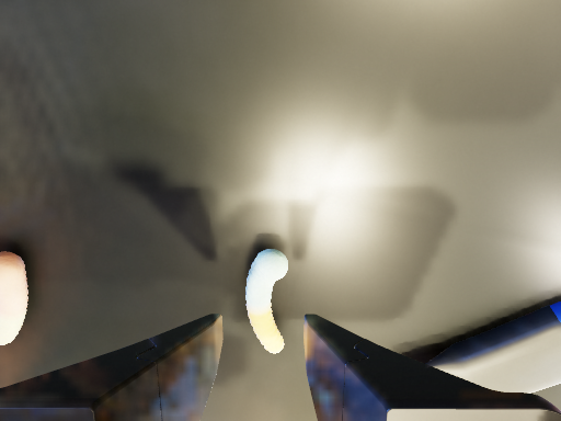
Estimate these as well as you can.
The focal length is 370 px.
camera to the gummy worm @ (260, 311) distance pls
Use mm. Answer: Its depth is about 143 millimeters.
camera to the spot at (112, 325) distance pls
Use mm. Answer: Its depth is about 163 millimeters.
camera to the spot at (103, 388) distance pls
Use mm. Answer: Its depth is about 61 millimeters.
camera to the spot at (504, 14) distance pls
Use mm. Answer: Its depth is about 93 millimeters.
